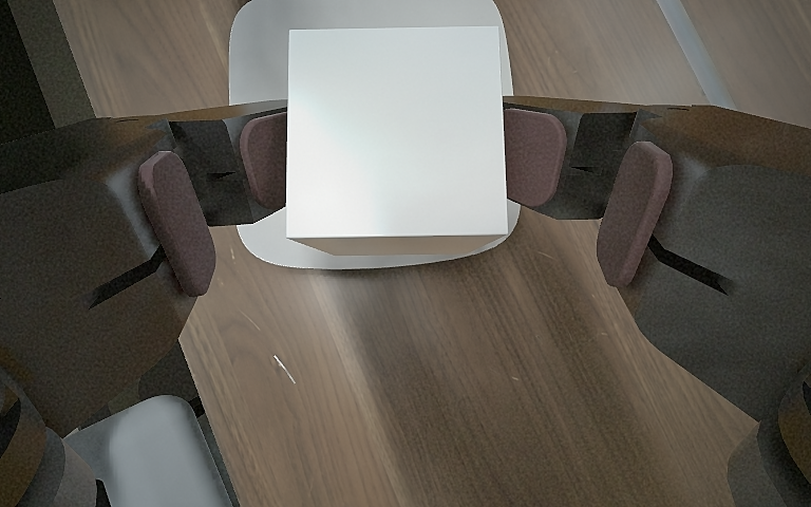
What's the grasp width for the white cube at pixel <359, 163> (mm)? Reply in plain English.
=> roughly 65 mm
